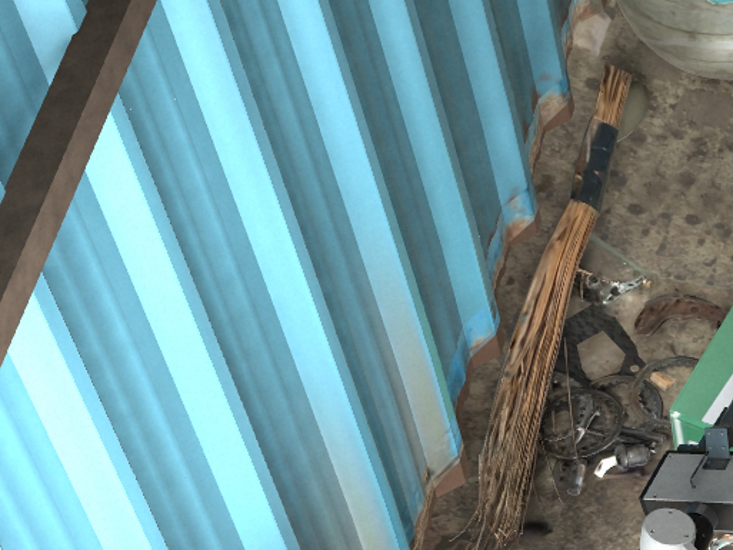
Operator: Measured from the camera, is the rusty brown brake shoe @ x=659, y=307 farther than pixel x=100, y=132?
Robot: Yes
Operator: How much is the distance from the rusty brown brake shoe @ x=659, y=307 to pixel x=527, y=393?
Robot: 0.8 ft
Operator: Checking: how far is pixel x=536, y=419 from my camera right now?
Robot: 12.3 ft
Operator: What's the camera depth reading for pixel x=470, y=526?
Robot: 11.9 ft
Operator: What's farther from the viewpoint: pixel x=23, y=310 or pixel x=546, y=253?
Robot: Pixel x=546, y=253
Operator: How far off is pixel x=596, y=206 from pixel x=536, y=419?
Robot: 1.1 ft
Operator: what is distance of pixel x=596, y=206 to the camera
Robot: 12.9 ft
Operator: Could you estimate how far pixel x=527, y=393 is from the camera?
Robot: 12.3 ft
